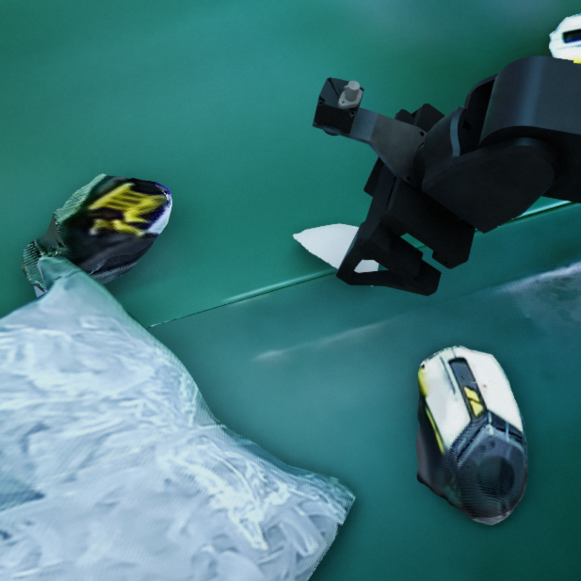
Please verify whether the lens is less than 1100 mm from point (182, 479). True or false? true
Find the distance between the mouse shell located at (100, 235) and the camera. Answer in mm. Around 675 mm.
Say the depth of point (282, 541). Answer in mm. 582 mm, roughly.
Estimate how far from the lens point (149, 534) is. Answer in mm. Roughly 570 mm from the viewpoint.
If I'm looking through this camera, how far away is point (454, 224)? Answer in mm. Close to 584 mm.
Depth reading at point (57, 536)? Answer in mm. It's 579 mm away.
